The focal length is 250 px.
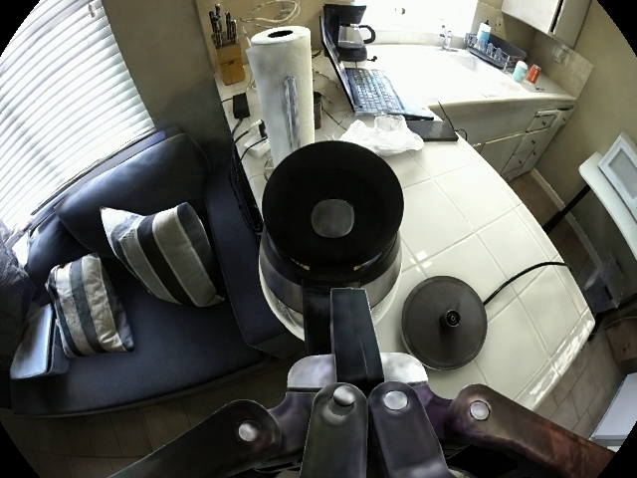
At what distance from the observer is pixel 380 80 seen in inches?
27.77

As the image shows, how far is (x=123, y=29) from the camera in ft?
1.624

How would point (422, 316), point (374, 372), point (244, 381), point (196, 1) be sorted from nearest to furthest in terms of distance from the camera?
point (374, 372), point (422, 316), point (196, 1), point (244, 381)

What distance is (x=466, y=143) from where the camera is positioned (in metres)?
0.565

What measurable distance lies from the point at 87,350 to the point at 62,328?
154mm

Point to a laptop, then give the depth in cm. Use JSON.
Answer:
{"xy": [361, 88], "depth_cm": 67.1}

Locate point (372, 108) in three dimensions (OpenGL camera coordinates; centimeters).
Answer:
(14.7, 35.5, -61.3)

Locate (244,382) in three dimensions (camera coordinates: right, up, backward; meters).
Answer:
(-0.373, -0.723, -1.093)

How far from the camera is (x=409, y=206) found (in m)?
0.465

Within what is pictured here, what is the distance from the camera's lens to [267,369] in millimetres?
1130

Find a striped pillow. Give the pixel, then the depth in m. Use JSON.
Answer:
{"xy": [177, 276], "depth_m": 0.699}

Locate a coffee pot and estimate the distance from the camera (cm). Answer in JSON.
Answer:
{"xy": [349, 38], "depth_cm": 76.4}

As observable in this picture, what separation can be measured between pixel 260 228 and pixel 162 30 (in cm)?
121.7

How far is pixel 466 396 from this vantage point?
41mm

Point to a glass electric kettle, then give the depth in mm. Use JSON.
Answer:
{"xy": [311, 229], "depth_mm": 157}

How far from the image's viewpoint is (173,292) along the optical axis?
2.418 feet

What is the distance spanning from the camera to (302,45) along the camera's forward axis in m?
0.275

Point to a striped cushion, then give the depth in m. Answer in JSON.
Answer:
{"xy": [97, 303], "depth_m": 0.698}

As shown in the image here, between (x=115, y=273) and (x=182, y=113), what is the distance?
32.29 inches

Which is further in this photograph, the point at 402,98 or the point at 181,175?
the point at 181,175

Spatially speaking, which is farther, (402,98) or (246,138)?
(402,98)

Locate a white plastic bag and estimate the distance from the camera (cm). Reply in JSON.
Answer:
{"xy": [388, 139], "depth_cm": 50.1}

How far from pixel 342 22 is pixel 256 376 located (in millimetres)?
1637
